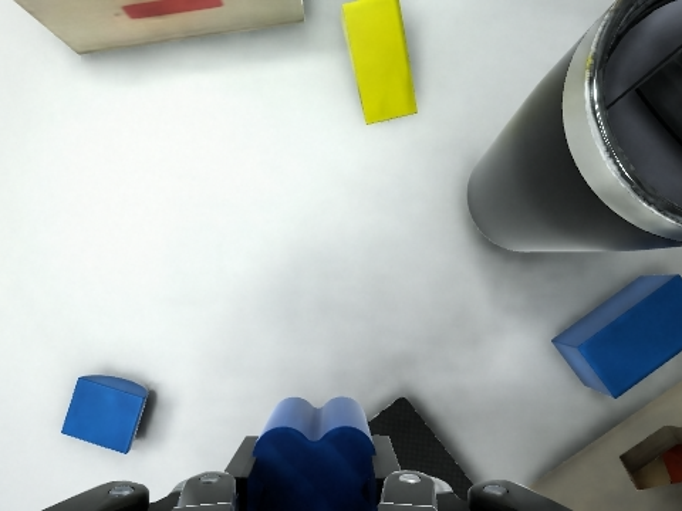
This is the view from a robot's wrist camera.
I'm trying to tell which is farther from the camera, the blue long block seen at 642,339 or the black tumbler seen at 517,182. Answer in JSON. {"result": "blue long block"}
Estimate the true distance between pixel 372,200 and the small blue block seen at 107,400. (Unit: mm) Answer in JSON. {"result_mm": 172}
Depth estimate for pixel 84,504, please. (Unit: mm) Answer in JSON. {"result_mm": 96}
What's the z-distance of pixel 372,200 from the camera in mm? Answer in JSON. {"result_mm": 258}
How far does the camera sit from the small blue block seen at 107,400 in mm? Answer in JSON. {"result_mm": 234}
